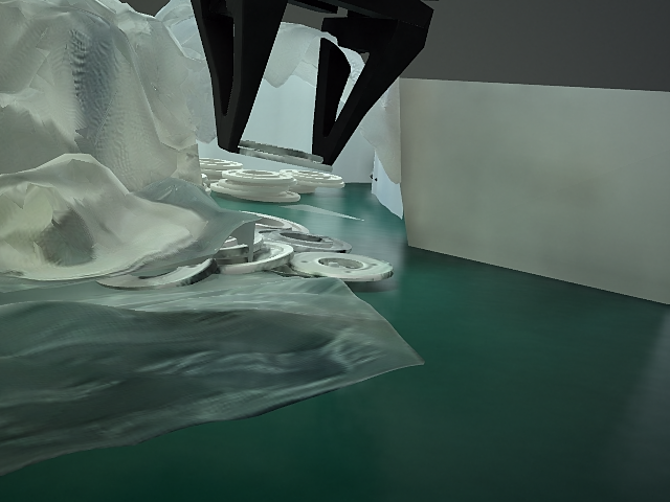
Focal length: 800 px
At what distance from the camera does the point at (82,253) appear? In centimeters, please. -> 28.3
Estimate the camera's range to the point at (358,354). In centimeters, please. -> 16.9
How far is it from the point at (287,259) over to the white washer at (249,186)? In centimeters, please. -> 21.6
